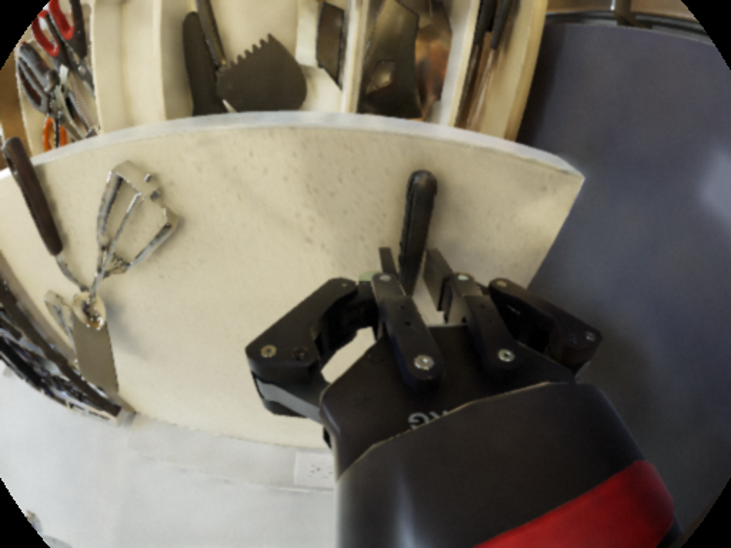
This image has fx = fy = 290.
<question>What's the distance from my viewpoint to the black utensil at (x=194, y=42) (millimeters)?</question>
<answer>That's 184 mm.</answer>
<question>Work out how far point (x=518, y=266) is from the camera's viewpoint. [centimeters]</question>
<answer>Point (x=518, y=266) sits about 20.1 cm away.</answer>
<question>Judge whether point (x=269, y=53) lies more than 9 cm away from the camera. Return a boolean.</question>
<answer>true</answer>
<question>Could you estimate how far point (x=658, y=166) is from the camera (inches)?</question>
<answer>It's about 3.4 in away.</answer>
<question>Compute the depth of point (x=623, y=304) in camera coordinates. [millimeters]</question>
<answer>It's 116 mm away.</answer>
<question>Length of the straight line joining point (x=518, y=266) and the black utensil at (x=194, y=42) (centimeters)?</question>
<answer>36.6 cm</answer>
